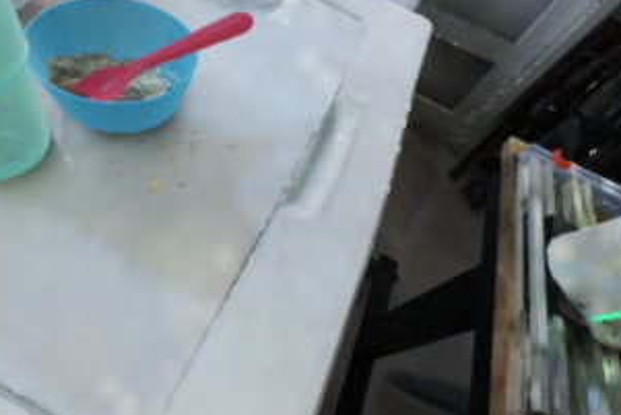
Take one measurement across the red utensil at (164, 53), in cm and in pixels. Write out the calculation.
Physical span ≈ 14.5 cm
Endpoints: (84, 94), (249, 12)
Apparent span = √((249 - 84)² + (94 - 12)²) = 184 px
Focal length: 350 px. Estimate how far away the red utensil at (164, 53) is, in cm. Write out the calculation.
Distance from the camera = focal length × physical span / apparent span = 350 × 14.5 / 184 = 27.6 cm
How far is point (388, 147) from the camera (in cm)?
35.6
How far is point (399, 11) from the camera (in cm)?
51.9
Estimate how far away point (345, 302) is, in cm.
25.7
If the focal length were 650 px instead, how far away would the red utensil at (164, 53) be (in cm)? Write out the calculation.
Distance from the camera = focal length × physical span / apparent span = 650 × 14.5 / 184 = 51.2 cm
